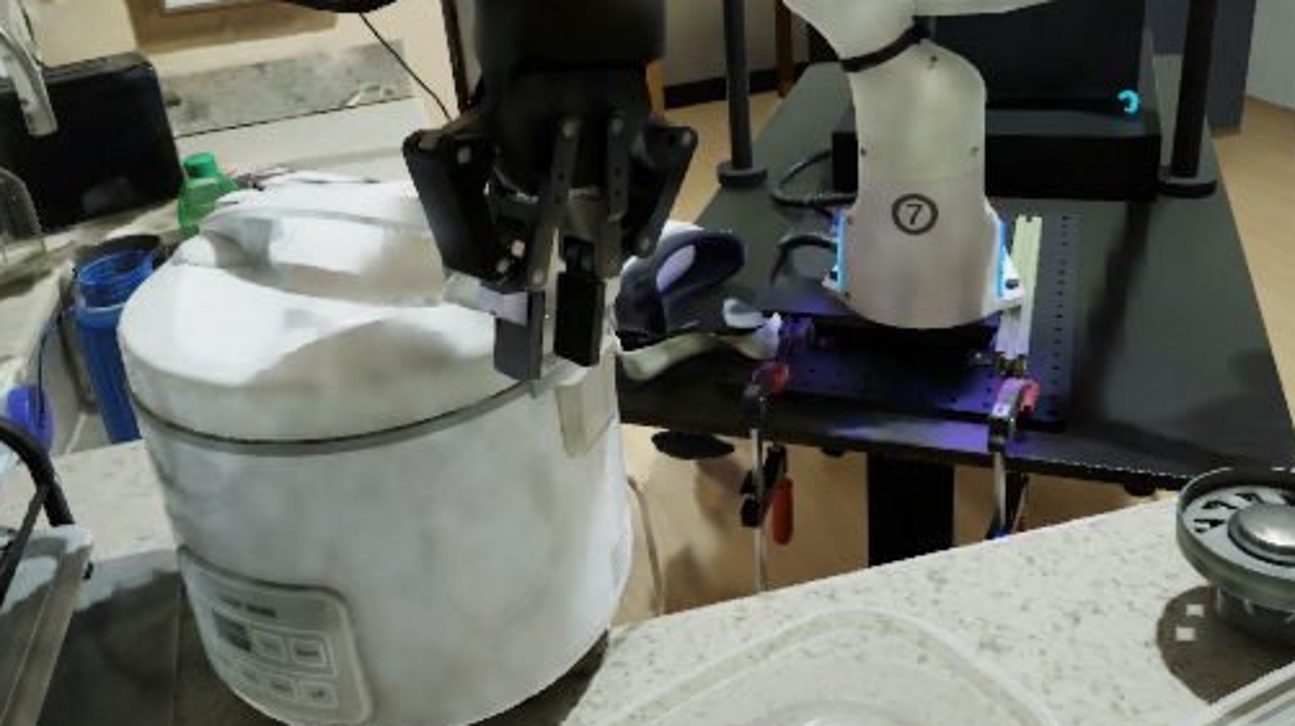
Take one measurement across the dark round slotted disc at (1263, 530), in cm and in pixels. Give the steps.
Actual size ≈ 9.4 cm
Edge pixels: (1263, 467), (1263, 642)
Apparent size = 642 - 467 = 175 px
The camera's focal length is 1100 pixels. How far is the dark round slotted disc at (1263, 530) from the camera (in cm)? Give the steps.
Distance from the camera = focal length · actual size / apparent size = 1100 · 9.4 / 175 = 59.1 cm
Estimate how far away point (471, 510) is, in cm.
52.1
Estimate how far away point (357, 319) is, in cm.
52.6
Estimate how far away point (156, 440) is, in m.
0.539
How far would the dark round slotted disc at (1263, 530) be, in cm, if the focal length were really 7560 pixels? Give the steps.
Distance from the camera = focal length · actual size / apparent size = 7560 · 9.4 / 175 = 406.1 cm
